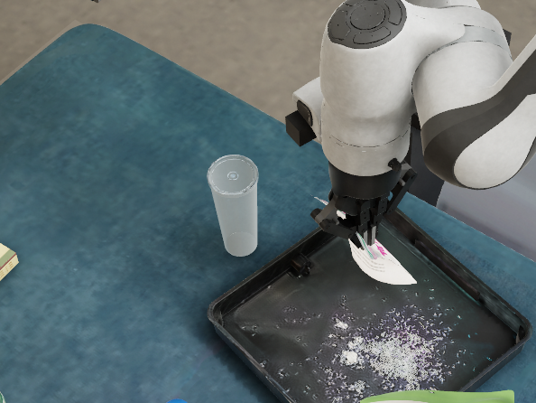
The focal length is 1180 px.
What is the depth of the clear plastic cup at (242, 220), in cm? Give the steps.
Actual span: about 4.6 cm
Edges: (219, 224), (257, 219)
Apparent span = sqrt((257 - 219)^2 + (224 - 219)^2) = 38 px
Depth = focal length * actual span / apparent span = 1180 * 4.6 / 38 = 142.8 cm
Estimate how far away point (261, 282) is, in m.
1.439
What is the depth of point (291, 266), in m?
1.462
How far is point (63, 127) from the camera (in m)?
1.634
